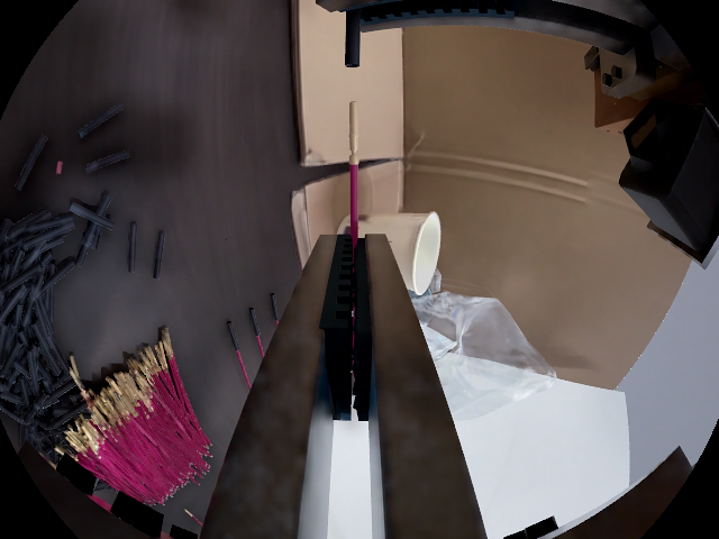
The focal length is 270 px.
So which is further, the surface at (x=216, y=156) or the surface at (x=109, y=225)? Use a full sentence. Answer: Comparing how far the surface at (x=216, y=156) and the surface at (x=109, y=225) are from the camera, the farther is the surface at (x=216, y=156).
Is it more than 20cm from the camera to the surface at (x=147, y=414)? (Y/N) Answer: N.
I need to know which of the surface at (x=237, y=465) and the surface at (x=312, y=145) is farther from the camera. Use a full sentence. Answer: Comparing how far the surface at (x=237, y=465) and the surface at (x=312, y=145) are from the camera, the farther is the surface at (x=312, y=145).
